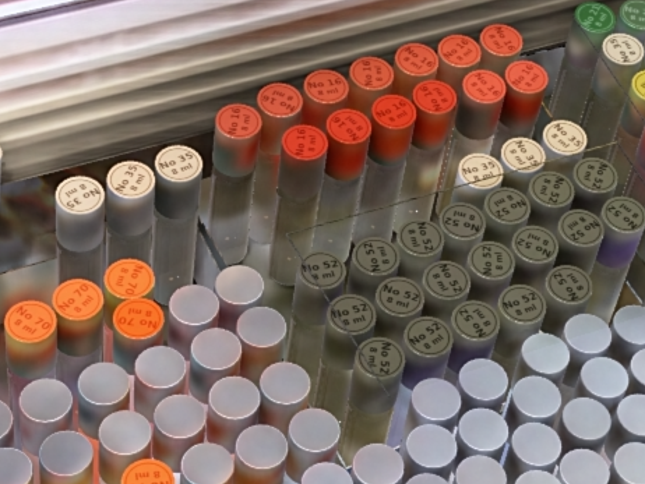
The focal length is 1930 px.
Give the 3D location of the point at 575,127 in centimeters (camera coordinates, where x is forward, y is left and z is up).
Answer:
(75.9, -10.0, 4.5)

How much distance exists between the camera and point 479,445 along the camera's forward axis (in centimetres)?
66.5

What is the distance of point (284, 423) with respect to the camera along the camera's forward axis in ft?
2.224

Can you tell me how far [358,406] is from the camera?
2.281 feet

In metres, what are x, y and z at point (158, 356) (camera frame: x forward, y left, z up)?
(0.676, 0.057, -0.040)

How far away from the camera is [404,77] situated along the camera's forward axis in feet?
2.530

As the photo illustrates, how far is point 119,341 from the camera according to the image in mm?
684

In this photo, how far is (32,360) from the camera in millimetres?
683

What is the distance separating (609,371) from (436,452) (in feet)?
0.242

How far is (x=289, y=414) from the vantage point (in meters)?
0.674

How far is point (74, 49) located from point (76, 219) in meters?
0.062

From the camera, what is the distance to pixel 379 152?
2.502 ft

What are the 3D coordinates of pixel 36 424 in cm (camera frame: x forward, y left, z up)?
(65.7, 9.5, -6.1)

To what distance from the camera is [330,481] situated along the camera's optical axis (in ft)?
2.138
